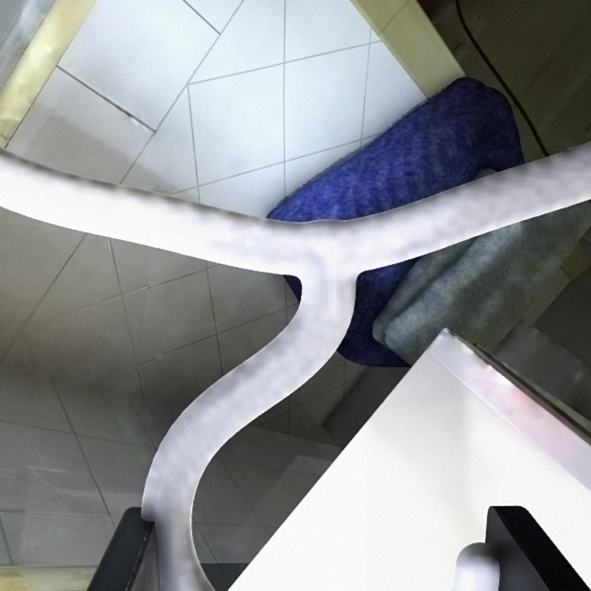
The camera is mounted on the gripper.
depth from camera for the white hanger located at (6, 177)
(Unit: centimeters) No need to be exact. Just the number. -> 9
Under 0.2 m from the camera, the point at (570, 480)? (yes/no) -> No
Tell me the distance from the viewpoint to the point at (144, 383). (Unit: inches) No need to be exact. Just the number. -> 29
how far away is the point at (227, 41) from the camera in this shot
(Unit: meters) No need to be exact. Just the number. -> 0.56
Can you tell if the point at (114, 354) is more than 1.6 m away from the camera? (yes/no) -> No
